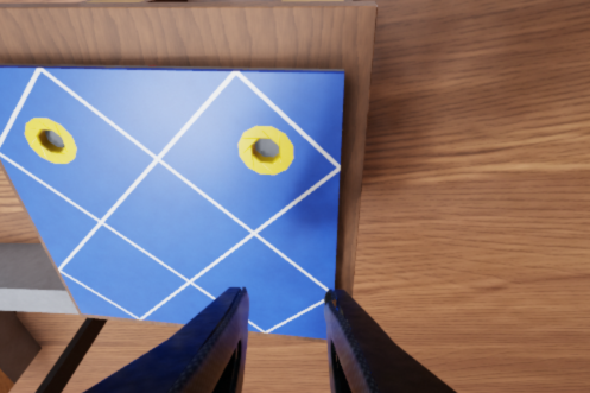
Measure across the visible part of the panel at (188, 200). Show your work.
True size ≈ 12.3 cm
Endpoints: (20, 197), (338, 204)
Size in pixels = √((338 − 20)² + (204 − 197)²) = 318 px
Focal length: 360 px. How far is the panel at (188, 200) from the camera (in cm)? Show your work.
Depth = focal length × true size ÷ size in pixels = 360 × 12.3 ÷ 318 = 13.9 cm
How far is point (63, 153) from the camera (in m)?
0.128
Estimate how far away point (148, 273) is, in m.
0.158
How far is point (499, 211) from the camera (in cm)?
26.6
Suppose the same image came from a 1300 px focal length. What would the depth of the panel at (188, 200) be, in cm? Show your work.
Depth = focal length × true size ÷ size in pixels = 1300 × 12.3 ÷ 318 = 50.3 cm
